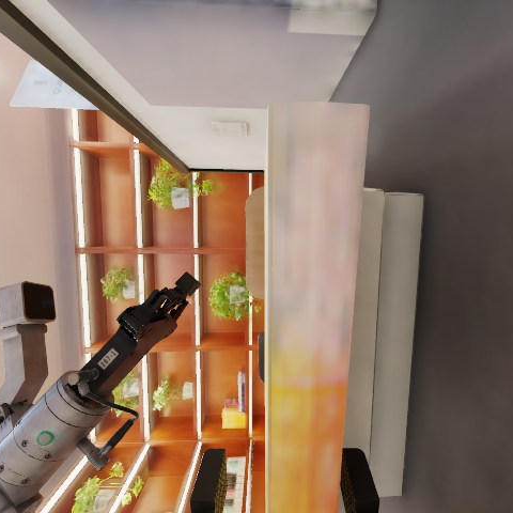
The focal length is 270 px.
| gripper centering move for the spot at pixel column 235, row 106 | left by 2.3 in, up by 8.6 in |
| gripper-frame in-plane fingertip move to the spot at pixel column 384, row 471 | right by 2.3 in, down by 2.1 in |
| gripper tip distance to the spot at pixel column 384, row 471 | 3.6 in |
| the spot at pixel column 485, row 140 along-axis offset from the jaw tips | 1.0 in |
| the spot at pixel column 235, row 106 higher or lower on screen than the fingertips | higher |
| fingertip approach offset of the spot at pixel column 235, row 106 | 11.8 in |
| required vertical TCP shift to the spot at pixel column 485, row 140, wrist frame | up by 4.8 in |
